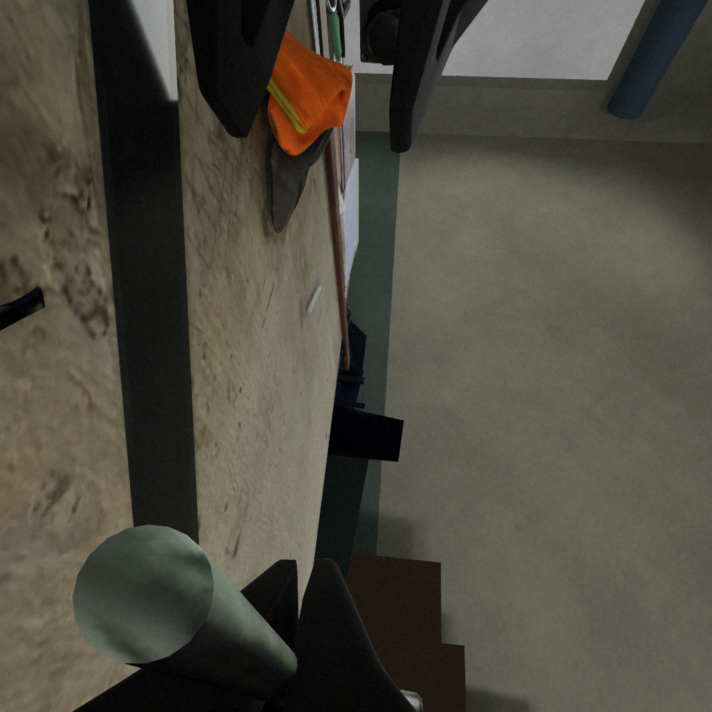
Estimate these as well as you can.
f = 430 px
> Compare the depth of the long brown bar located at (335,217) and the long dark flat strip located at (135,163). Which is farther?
long brown bar
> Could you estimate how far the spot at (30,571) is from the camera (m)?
0.163
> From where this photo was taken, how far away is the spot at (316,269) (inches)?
30.7
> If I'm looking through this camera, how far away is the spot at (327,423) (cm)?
112.5
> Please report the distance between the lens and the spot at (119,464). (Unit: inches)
8.5
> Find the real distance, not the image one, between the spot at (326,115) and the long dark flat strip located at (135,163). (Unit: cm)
25.3
